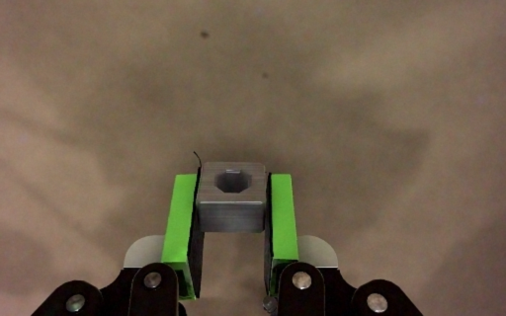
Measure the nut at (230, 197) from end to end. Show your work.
True size ≈ 2.5 cm
Edges: (230, 161), (230, 232)
Apparent size = 232 - 161 = 71 px
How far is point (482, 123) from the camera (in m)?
0.15
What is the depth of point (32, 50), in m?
0.14
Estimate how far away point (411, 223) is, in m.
0.19
